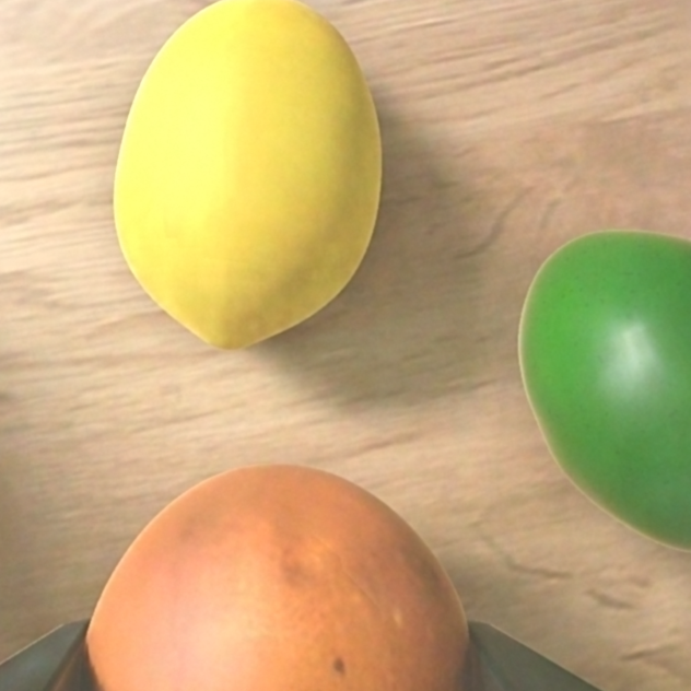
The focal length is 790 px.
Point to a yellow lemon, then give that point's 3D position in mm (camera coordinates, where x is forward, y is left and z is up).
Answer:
(238, 200), at (167, 23, 31)

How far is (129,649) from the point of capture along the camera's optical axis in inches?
5.40

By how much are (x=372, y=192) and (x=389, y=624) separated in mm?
97

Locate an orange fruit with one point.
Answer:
[244, 623]

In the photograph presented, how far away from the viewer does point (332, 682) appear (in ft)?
0.424

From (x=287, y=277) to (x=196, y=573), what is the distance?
0.224ft

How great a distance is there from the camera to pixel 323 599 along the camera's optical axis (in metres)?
0.135

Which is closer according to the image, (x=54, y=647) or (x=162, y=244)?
(x=54, y=647)

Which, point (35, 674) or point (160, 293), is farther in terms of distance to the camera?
point (160, 293)

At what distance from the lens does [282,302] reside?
0.182 metres

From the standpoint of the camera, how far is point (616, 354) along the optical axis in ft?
0.588

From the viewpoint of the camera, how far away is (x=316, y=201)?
173 millimetres

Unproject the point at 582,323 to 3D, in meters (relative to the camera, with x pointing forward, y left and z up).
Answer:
(0.186, -0.054, 0.006)

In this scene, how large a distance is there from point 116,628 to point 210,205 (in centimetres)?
8.6

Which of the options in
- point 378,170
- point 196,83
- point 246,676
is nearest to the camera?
point 246,676

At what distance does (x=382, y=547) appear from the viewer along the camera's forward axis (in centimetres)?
14.8

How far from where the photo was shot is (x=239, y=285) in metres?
0.175

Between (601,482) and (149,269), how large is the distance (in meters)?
0.115

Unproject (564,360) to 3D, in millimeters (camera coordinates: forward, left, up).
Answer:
(188, -50, -3)
